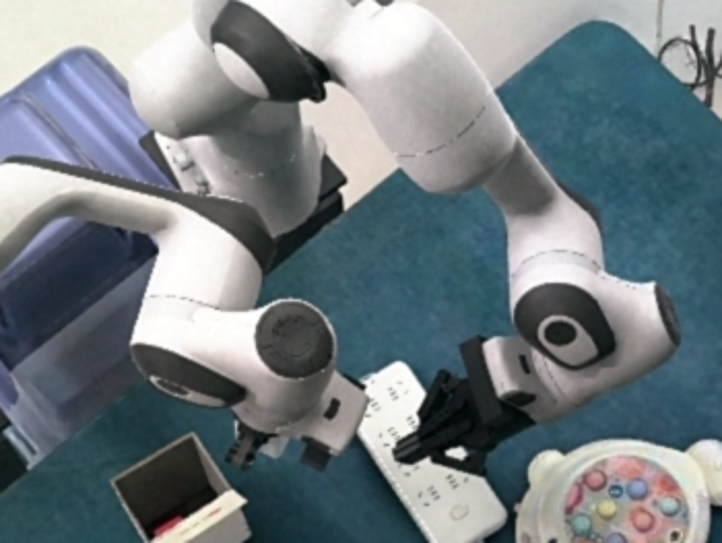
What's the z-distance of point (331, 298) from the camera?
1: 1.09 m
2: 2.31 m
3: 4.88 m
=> 2
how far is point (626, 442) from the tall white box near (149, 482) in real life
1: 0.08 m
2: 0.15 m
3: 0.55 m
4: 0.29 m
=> 3
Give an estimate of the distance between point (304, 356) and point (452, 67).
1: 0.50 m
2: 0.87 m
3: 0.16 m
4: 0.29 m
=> 4
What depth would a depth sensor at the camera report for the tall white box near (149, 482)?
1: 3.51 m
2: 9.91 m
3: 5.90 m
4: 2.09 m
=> 4
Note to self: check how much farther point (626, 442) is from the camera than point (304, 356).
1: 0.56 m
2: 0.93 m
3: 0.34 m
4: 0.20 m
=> 1
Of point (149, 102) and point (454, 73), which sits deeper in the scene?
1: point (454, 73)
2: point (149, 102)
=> 2
